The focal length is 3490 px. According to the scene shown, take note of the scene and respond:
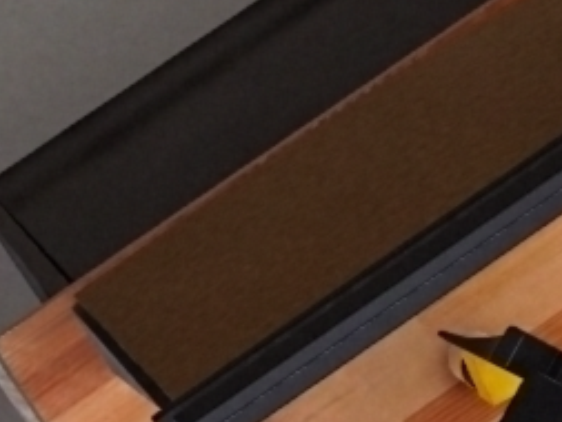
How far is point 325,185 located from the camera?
6.163 feet

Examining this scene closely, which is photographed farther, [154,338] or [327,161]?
[327,161]

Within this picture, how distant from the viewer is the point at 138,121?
2361 millimetres

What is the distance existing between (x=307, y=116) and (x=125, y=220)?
131 millimetres

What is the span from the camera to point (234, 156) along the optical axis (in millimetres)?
2083

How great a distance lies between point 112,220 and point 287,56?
20.5 cm

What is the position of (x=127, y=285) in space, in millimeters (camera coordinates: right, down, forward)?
(-85, 41, 1945)

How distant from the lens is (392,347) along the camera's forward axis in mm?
2046

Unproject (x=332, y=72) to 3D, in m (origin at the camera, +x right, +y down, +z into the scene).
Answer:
(0.031, -0.085, 2.136)

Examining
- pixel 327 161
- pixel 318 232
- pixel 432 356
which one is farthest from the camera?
pixel 432 356

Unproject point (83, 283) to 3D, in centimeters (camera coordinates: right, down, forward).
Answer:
(-11.4, 4.1, 200.5)

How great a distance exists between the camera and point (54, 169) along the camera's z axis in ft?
7.811

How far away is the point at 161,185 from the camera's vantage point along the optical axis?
2.131 metres

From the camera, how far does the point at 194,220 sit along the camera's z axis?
1.990m

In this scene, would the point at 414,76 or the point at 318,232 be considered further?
the point at 414,76

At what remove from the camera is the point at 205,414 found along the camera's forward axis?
1619mm

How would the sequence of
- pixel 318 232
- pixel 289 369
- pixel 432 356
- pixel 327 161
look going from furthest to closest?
pixel 432 356 → pixel 327 161 → pixel 318 232 → pixel 289 369

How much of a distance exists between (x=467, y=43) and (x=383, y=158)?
163 millimetres

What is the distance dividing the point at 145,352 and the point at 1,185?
0.675 m

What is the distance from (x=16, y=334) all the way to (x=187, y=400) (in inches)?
14.47

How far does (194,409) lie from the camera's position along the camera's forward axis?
5.367ft

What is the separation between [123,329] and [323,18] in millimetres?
497

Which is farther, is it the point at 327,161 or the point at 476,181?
the point at 327,161
